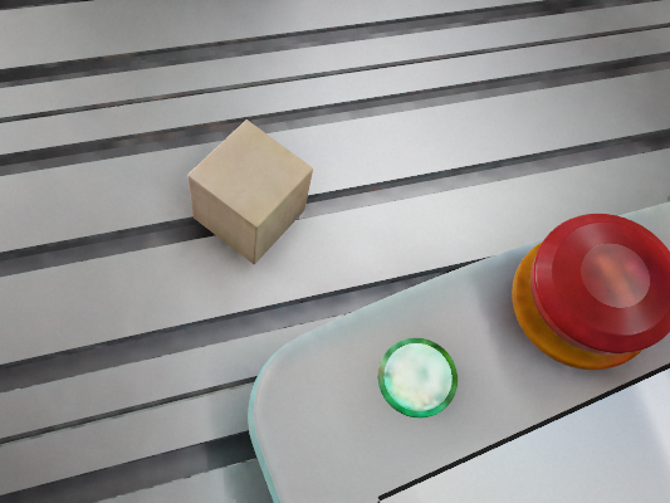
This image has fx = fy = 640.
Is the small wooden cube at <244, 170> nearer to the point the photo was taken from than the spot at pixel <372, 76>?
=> yes
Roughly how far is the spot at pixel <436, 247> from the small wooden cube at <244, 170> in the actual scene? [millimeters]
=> The estimated distance from the small wooden cube at <244, 170> to the spot at pixel <436, 247> is 80 mm.
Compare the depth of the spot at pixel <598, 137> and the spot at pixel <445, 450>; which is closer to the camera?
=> Of the spot at pixel <598, 137> and the spot at pixel <445, 450>, the lower depth value goes to the spot at pixel <445, 450>.
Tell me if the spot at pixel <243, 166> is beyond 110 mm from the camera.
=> yes
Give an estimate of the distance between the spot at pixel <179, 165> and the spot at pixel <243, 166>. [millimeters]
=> The spot at pixel <179, 165> and the spot at pixel <243, 166> are 44 mm apart.
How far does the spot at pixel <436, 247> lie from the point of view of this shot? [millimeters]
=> The distance from the camera to the spot at pixel <436, 247> is 243 mm.
